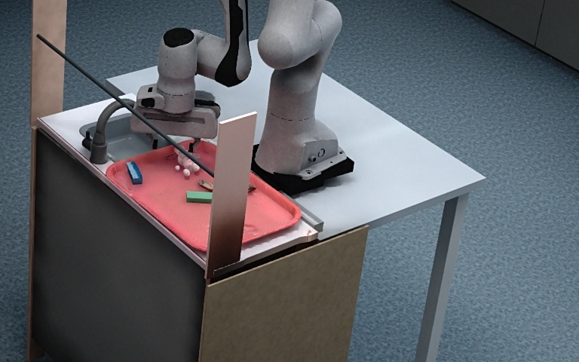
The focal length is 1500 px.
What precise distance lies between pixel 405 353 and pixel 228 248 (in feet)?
3.92

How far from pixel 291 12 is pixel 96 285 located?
0.85m

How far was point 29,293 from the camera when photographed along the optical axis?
3.90 meters

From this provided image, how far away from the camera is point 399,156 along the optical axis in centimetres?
371.8

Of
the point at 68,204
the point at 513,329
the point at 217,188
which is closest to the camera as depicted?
the point at 217,188

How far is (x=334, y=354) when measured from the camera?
11.783 ft

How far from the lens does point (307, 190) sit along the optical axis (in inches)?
138.96

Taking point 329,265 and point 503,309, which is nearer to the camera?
point 329,265

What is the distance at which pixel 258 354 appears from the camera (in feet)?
11.13

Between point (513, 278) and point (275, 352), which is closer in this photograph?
point (275, 352)

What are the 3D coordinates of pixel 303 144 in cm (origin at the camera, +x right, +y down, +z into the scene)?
(3.2, -8.4, 344.4)

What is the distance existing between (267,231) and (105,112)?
1.603 ft

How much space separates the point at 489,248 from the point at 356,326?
645 millimetres

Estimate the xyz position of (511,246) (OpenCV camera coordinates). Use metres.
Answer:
(0.707, 0.208, 4.763)

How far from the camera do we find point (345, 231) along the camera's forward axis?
3.40 meters

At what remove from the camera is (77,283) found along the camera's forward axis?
369.3 cm

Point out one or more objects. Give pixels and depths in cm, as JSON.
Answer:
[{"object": "blue block", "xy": [133, 173], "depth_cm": 343.5}, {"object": "green block", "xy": [195, 197], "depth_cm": 338.6}]

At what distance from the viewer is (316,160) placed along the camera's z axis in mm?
3511
